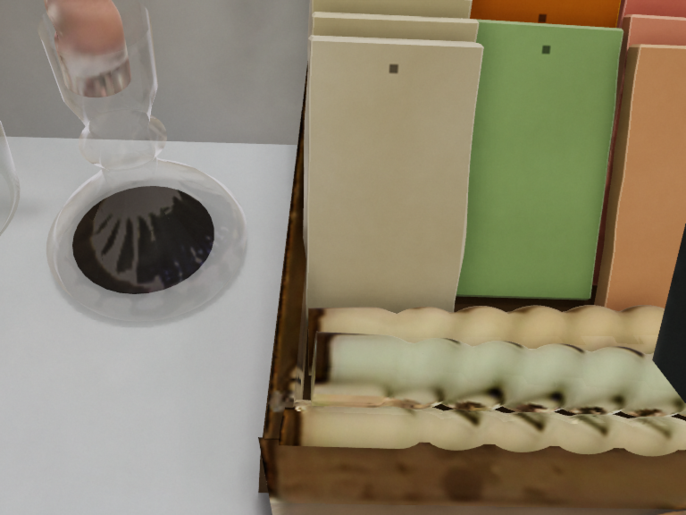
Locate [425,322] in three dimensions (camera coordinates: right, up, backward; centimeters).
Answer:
(2.5, -2.0, -21.4)

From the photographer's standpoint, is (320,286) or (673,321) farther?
(320,286)

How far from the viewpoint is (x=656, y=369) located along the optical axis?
205mm

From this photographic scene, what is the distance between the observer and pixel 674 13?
0.227 m

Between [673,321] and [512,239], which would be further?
[512,239]

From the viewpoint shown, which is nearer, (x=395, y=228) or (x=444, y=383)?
(x=444, y=383)

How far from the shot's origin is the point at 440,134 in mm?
209

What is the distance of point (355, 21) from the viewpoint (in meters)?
0.205

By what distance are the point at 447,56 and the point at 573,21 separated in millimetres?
55

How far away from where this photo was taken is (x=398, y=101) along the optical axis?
20.5 centimetres

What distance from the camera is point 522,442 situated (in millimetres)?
194

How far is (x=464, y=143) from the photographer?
0.210 m

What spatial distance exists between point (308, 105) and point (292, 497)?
4.32 inches

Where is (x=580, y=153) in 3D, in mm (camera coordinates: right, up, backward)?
(78, 34, -229)

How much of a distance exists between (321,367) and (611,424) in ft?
0.279

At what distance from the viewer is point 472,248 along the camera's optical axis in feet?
0.771

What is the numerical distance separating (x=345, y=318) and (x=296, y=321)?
15 millimetres
